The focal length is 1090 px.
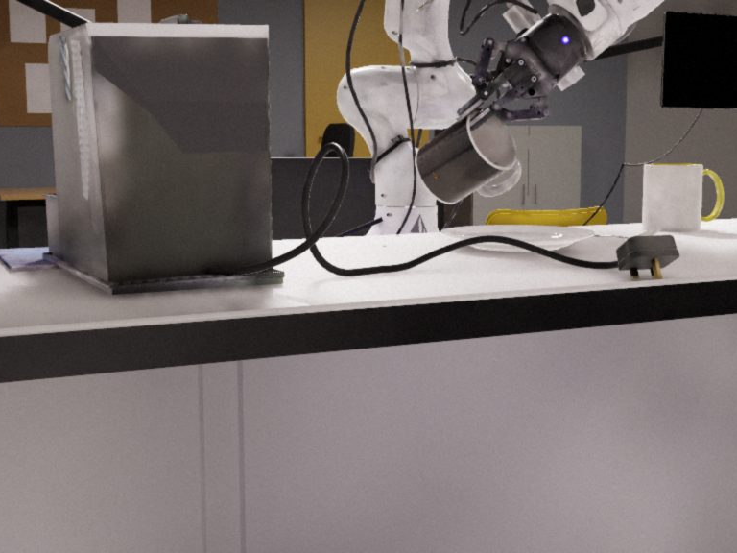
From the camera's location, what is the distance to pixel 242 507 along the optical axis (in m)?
0.867

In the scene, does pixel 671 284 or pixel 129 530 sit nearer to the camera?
pixel 129 530

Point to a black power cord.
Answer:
(630, 255)

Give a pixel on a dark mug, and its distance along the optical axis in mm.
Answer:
[480,148], 1441 mm

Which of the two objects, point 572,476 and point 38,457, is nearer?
point 38,457

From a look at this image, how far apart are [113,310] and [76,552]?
0.622ft

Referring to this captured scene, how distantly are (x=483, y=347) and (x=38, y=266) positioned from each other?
1.587ft

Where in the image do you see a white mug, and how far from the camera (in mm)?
(664, 192), 1552 mm

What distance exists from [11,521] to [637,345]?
1.893 ft

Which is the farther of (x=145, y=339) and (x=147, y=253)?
(x=147, y=253)

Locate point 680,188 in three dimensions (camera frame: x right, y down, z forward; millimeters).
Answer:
(442, -124, 1545)

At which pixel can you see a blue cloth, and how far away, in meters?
[24,260], 1.181 meters

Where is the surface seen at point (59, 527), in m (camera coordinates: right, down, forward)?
(-0.231, 0.188, 0.812)

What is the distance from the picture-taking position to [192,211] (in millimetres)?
1000

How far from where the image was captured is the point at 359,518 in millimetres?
921

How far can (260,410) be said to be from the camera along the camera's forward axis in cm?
87.1

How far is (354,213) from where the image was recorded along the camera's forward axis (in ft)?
7.942

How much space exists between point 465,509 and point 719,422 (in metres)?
0.293

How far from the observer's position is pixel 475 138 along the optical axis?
1437 mm

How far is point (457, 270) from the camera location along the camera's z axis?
1.128m

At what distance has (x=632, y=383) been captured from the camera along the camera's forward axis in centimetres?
103.1
